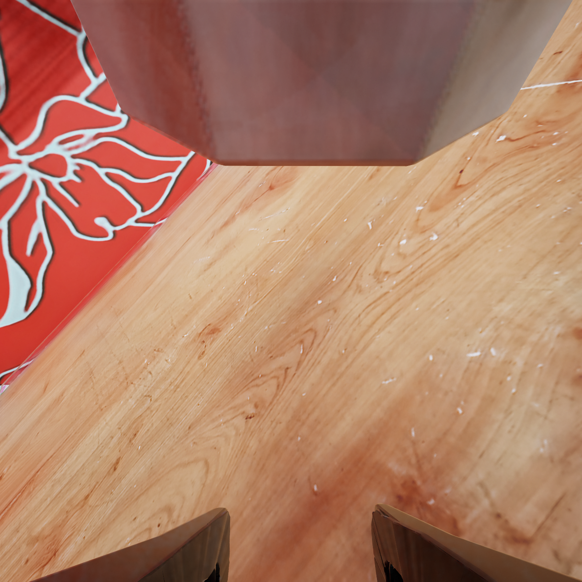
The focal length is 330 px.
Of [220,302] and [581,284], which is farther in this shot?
[220,302]

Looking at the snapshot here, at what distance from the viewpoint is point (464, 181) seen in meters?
0.202

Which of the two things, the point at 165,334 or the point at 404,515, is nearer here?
the point at 404,515

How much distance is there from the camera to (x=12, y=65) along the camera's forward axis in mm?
335

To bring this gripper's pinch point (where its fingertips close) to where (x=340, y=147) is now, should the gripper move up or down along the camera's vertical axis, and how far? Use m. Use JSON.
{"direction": "up", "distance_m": 0.075}

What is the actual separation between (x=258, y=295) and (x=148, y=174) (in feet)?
0.955

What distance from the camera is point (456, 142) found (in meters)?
0.223

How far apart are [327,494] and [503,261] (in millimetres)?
138

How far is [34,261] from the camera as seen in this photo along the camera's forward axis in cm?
41.5

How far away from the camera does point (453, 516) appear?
12.2 centimetres

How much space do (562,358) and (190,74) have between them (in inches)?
6.30

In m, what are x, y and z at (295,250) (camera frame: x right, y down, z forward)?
(0.004, -0.031, 0.257)

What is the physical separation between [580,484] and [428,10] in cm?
14.8

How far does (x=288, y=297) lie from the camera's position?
9.17 inches

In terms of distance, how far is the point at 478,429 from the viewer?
0.131m

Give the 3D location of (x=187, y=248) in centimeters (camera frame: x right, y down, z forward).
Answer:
(-11.4, -4.7, 36.5)

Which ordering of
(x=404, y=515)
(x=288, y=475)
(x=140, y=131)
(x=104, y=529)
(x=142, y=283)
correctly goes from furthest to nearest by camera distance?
(x=140, y=131) → (x=142, y=283) → (x=104, y=529) → (x=288, y=475) → (x=404, y=515)

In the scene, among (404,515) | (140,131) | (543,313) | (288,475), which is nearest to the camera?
(404,515)

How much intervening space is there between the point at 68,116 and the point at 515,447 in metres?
0.488

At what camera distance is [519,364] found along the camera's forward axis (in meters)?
0.135

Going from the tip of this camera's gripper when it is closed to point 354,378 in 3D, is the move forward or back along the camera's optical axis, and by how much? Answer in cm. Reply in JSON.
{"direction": "forward", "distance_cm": 8.6}

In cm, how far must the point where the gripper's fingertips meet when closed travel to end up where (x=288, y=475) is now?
8.3

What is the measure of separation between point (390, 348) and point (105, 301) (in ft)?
1.214

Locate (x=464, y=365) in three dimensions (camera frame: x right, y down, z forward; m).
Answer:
(0.076, 0.033, 0.147)

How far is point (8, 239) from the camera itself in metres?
0.393

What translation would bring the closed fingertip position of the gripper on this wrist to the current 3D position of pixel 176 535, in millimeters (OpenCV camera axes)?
(-22, -21, -28)

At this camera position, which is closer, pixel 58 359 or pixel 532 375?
pixel 532 375
